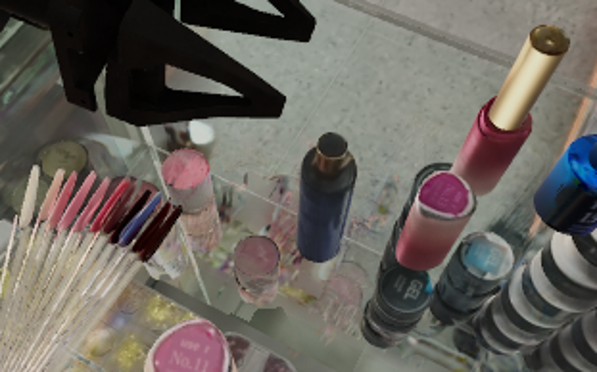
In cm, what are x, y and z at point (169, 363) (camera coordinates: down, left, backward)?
(5.0, 3.6, -14.5)

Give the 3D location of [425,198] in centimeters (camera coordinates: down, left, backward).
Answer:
(0.8, -5.3, -23.3)

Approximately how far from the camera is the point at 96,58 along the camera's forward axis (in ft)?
0.94

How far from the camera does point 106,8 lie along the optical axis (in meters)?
0.28

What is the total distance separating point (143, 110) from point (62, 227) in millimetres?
70

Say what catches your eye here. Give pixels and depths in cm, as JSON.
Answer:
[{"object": "gel polish tube", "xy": [486, 163], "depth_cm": 26.9}, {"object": "nail color swatch ring", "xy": [39, 344], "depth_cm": 23.6}]

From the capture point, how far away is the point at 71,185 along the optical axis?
28.2 cm

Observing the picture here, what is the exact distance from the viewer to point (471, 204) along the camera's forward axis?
0.762ft

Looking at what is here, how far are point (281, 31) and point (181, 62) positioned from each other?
77mm

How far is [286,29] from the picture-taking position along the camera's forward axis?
0.31m

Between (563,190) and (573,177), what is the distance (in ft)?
0.03

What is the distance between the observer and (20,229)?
27.2 cm

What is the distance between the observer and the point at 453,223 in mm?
231

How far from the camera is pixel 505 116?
0.25m
